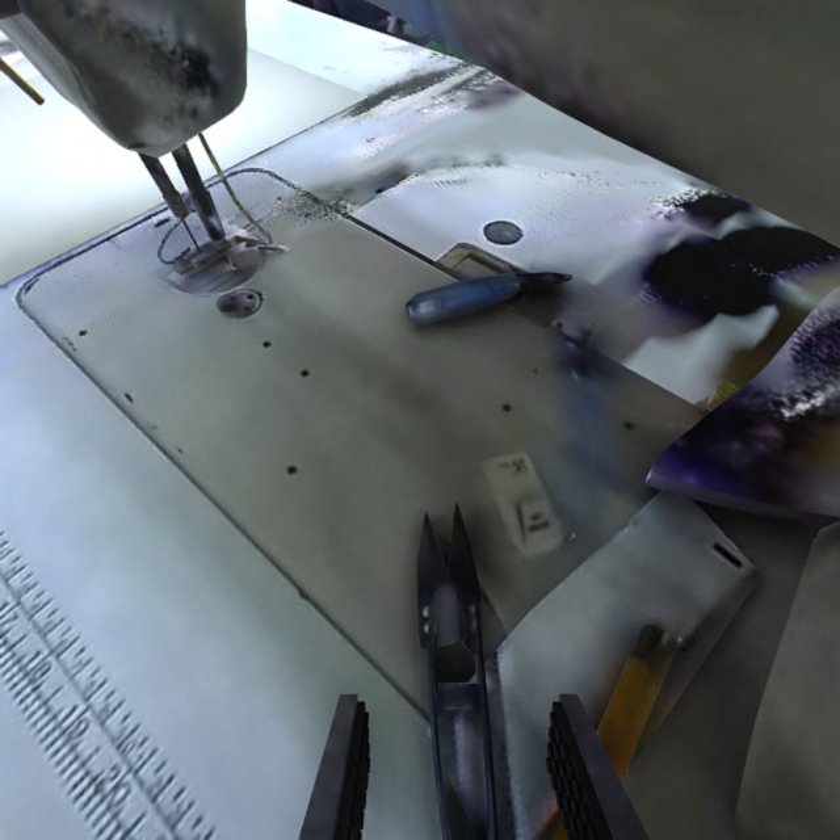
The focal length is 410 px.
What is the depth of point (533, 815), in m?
0.123
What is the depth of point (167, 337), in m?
0.219
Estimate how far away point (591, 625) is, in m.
0.150
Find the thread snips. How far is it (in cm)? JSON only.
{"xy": [436, 587], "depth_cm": 15.1}
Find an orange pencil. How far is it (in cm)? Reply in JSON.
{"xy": [633, 692], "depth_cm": 13.0}
